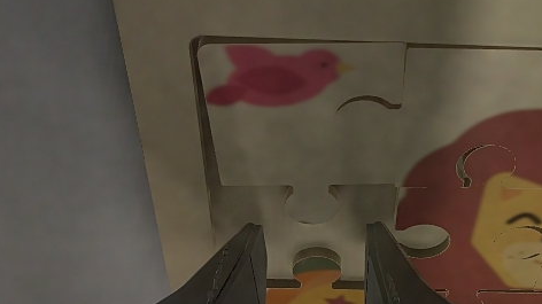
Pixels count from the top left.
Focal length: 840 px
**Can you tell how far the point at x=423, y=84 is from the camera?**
It's about 124 mm away.

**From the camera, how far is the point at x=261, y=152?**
The depth is 136 mm.

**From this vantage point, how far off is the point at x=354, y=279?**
Its depth is about 163 mm.

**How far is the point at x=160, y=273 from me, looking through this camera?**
Roughly 170 mm from the viewpoint.

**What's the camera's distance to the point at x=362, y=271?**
Around 161 mm.

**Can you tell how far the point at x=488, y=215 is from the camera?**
Close to 144 mm.

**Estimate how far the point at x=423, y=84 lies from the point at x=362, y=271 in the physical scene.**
About 51 mm apart.

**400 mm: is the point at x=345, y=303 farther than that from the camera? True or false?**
false

